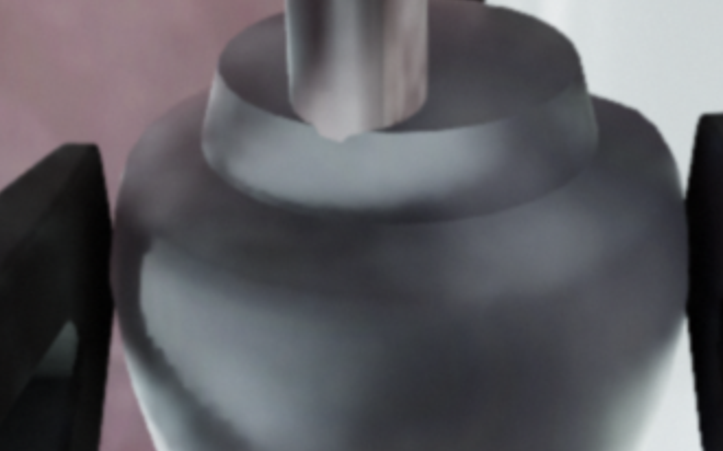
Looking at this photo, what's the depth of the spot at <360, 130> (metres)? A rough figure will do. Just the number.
0.10
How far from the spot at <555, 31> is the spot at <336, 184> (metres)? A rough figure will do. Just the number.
0.03
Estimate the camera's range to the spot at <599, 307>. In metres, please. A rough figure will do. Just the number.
0.10
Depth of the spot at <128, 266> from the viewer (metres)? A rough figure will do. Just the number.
0.11
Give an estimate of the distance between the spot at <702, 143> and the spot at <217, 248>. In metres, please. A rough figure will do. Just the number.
0.04
